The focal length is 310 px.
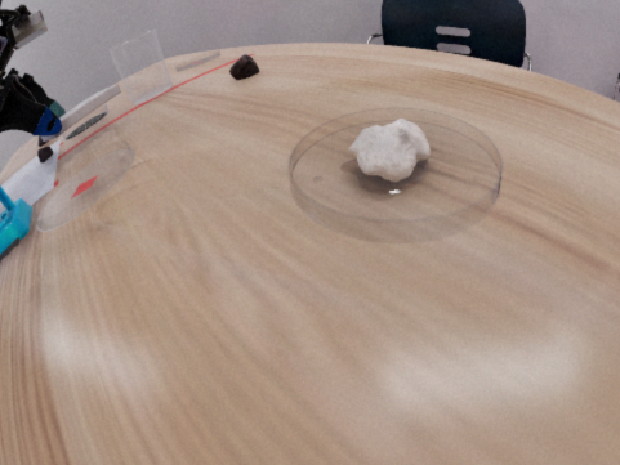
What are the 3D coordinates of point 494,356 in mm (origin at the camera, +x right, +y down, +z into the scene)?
(47, 32, 64)

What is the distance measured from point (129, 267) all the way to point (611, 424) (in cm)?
17.4

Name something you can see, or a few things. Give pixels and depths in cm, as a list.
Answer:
- clear plastic beaker (146, 75): 33.3 cm
- light grey rectangular block (67, 120): 24.7 cm
- clear petri dish (342, 196): 11.7 cm
- white mineral (400, 147): 10.8 cm

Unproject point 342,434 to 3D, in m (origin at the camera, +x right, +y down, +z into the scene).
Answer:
(0.007, 0.047, 0.060)

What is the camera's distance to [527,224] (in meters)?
0.09

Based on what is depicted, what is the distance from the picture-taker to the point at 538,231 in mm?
88

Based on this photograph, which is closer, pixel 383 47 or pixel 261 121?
pixel 261 121

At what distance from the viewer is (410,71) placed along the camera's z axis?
0.23 m

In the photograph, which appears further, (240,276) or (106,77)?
(106,77)

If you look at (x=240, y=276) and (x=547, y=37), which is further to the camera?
(x=547, y=37)

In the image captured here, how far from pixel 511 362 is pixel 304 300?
0.199ft

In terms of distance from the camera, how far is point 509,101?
0.545ft

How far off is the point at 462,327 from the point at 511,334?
0.57 inches

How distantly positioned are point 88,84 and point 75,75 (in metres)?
0.11

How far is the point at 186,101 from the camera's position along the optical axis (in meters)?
0.29

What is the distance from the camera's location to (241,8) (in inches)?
36.75

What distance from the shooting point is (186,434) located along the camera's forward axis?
0.211ft

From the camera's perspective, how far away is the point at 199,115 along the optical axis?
23.9 cm
